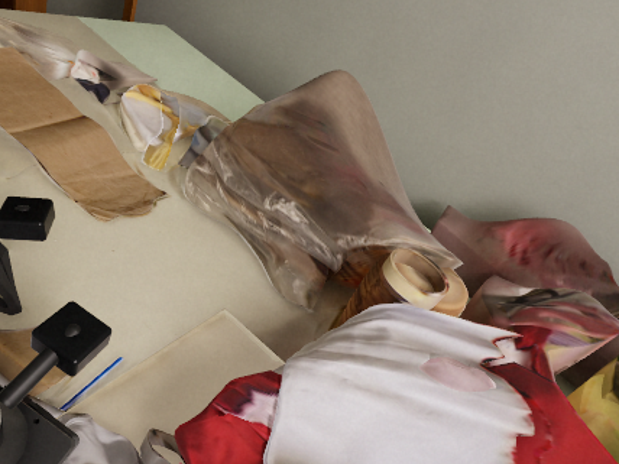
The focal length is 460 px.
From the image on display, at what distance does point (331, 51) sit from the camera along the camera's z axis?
3.942ft

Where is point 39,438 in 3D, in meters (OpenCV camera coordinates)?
(-0.190, 0.145, 0.289)

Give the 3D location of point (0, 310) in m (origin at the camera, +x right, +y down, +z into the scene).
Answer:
(-0.336, 0.085, 0.452)

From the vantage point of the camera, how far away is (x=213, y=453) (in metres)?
0.356

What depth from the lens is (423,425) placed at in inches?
16.66

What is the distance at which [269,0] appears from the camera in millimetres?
1280

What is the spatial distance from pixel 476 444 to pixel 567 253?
1.743 ft

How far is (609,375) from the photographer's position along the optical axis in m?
0.631

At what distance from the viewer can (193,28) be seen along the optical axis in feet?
4.825

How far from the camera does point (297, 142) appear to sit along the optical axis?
2.187ft

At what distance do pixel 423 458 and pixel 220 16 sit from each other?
1.351 m

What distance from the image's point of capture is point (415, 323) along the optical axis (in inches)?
21.38

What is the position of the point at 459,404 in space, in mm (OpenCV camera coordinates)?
(140, 171, 458)

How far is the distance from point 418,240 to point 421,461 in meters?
0.329

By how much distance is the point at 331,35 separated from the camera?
1193 mm
